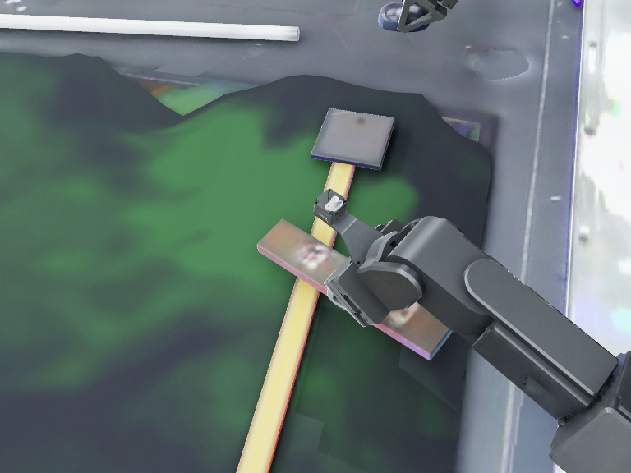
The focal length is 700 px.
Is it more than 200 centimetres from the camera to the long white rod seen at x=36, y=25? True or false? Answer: False.
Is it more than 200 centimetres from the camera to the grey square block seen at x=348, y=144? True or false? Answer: False.
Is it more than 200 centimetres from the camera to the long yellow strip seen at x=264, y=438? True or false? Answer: False.
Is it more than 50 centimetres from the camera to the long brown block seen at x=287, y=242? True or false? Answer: True.
